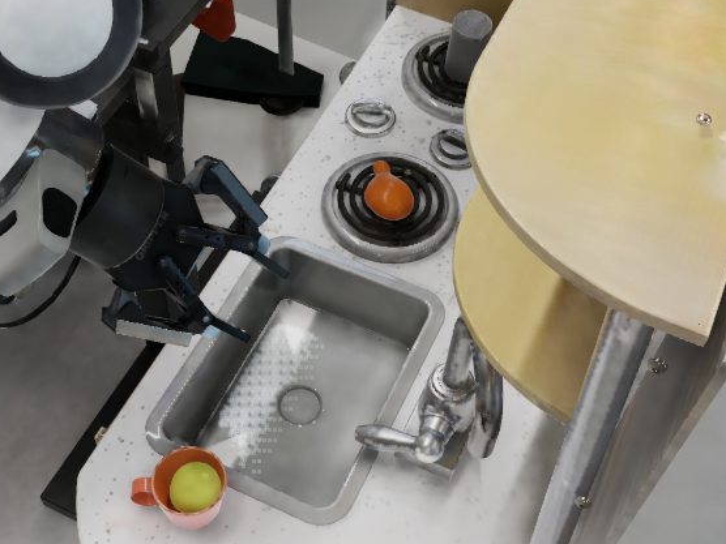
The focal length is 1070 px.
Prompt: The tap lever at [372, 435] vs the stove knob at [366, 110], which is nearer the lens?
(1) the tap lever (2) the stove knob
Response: 1

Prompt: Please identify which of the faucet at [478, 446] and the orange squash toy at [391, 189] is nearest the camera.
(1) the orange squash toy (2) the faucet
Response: 2

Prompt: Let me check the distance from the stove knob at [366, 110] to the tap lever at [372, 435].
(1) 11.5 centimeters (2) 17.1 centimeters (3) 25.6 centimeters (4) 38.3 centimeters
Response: 4

